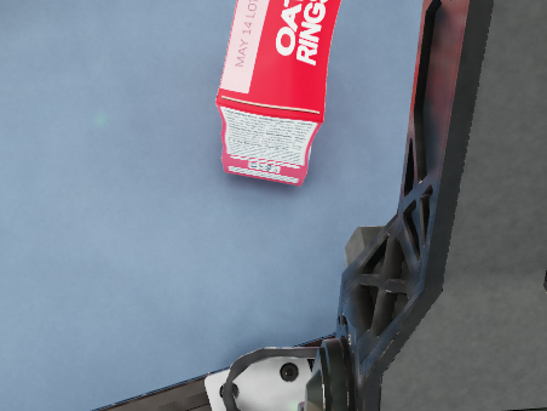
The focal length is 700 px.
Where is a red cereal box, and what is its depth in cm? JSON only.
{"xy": [266, 90], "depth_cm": 24.6}
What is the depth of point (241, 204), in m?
0.367
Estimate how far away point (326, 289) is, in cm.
36.7
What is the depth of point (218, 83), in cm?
37.3
